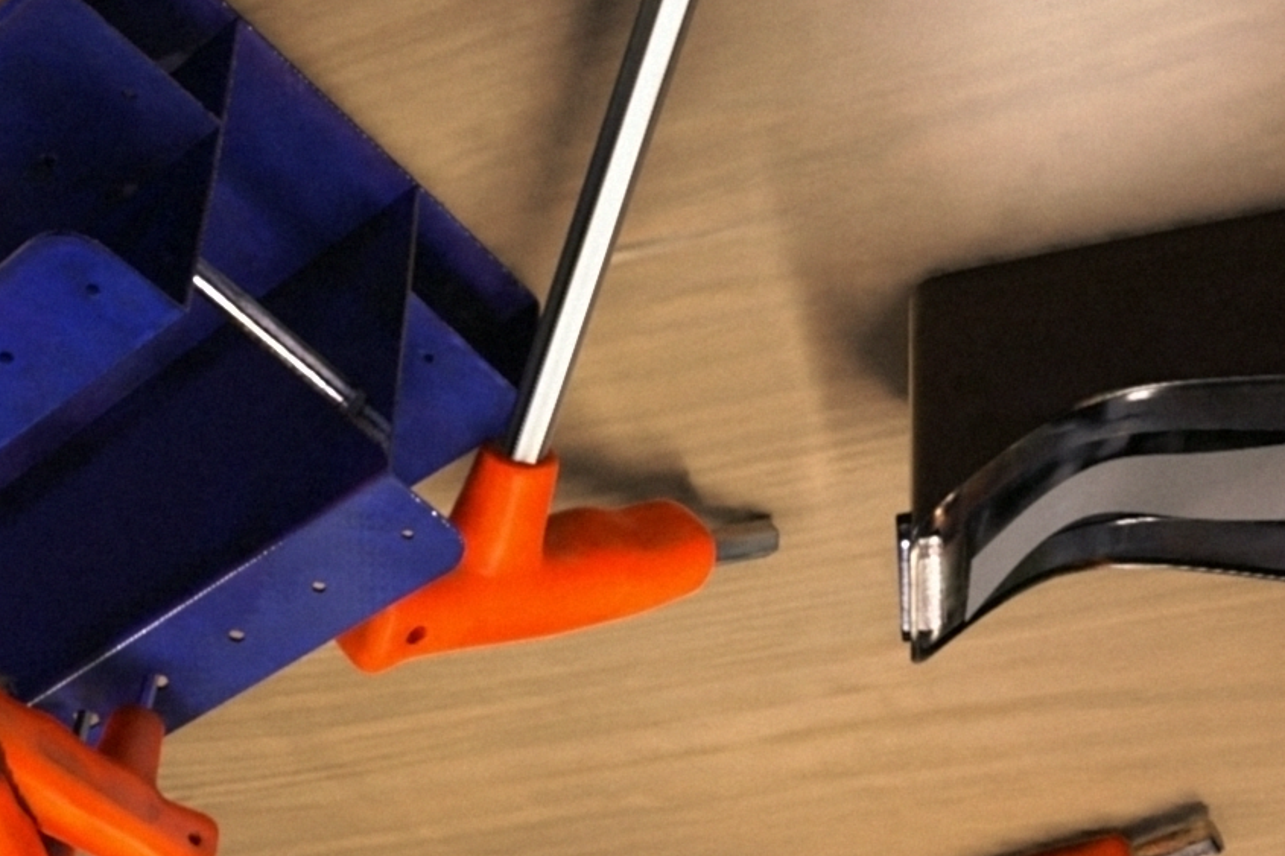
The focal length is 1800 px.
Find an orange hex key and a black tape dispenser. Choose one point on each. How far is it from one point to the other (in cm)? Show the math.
Orange hex key: at (516, 566), depth ~ 36.0 cm
Black tape dispenser: at (1203, 394), depth ~ 32.1 cm
Difference across the image ~ 12.4 cm
Depth difference = 36.0 - 32.1 = 3.9 cm
Straight-line distance = sqrt(difference across the image**2 + depth difference**2) = sqrt(12.4**2 + 3.9**2) = 13.0 cm
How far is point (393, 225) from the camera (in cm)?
34.8
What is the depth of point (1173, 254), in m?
0.34
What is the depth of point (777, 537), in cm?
41.2
